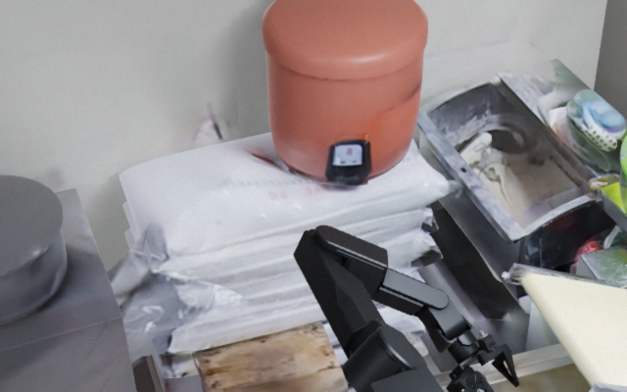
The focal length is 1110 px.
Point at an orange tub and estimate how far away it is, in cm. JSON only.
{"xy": [321, 79], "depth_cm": 267.1}
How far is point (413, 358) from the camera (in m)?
2.02
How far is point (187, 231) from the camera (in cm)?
279.3
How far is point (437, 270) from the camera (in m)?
3.25
